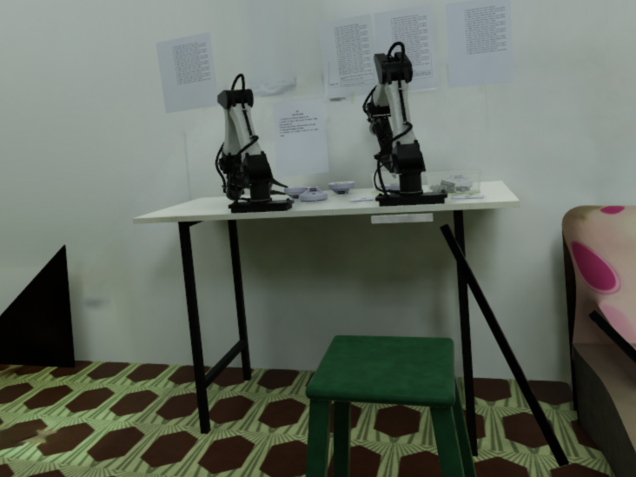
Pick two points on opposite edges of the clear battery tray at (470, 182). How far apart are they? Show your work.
True span: about 15.4 cm
Edges: (427, 183), (480, 180)
Apparent span = sqrt((480 - 427)^2 + (183 - 180)^2) = 53 px
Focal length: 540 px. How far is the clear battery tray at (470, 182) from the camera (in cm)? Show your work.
Distance from the camera = focal length * true span / apparent span = 540 * 15.4 / 53 = 156.9 cm
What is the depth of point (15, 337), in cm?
254.3
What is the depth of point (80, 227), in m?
2.464
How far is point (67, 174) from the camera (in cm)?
245.4
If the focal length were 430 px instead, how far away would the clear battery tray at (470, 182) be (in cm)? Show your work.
Distance from the camera = focal length * true span / apparent span = 430 * 15.4 / 53 = 124.9 cm
